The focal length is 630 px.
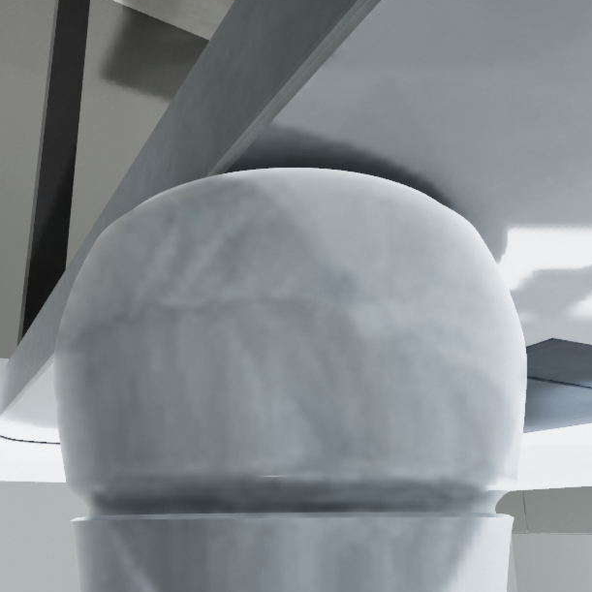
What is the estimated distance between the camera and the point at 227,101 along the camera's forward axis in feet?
0.259

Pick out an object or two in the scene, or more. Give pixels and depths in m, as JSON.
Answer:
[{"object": "white bottle", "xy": [358, 430], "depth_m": 0.060}]

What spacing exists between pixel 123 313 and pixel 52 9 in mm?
1147

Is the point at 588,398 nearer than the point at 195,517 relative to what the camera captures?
No

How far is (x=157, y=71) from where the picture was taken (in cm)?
118.6

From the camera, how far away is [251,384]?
0.060m

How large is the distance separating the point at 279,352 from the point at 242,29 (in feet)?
0.137

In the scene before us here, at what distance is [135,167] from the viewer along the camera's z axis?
11.4 centimetres

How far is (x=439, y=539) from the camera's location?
6.2cm

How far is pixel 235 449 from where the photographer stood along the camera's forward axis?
60mm

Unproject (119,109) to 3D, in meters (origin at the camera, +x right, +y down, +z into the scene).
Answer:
(-0.359, -0.376, 1.284)

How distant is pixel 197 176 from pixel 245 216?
0.020 meters

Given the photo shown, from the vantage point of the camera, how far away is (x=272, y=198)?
0.069 metres

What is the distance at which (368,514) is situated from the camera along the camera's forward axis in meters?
0.060

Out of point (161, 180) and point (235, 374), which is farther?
point (161, 180)

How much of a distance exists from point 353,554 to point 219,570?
0.013m

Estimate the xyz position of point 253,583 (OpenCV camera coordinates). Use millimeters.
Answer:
(-4, 27, 58)
